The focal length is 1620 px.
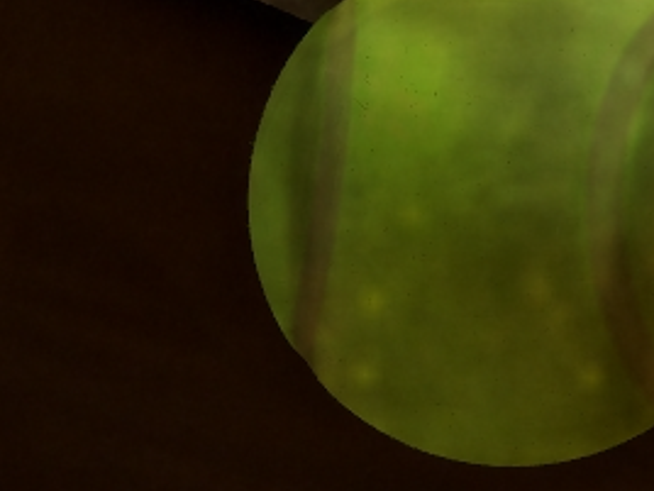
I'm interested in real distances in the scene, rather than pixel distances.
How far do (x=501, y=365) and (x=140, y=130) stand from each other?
81 millimetres

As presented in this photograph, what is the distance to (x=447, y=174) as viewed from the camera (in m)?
0.166

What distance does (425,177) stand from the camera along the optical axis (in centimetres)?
16.7

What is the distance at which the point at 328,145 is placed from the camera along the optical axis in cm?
17.5

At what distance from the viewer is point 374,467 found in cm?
23.3

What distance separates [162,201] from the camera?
0.232 metres

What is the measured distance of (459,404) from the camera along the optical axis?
0.175m

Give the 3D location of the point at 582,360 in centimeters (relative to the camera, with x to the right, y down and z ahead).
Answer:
(2.7, 1.2, 17.0)

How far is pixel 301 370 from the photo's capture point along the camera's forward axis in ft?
0.763

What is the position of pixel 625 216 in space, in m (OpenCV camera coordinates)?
(0.031, -0.003, 0.166)

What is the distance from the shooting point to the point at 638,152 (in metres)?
0.166
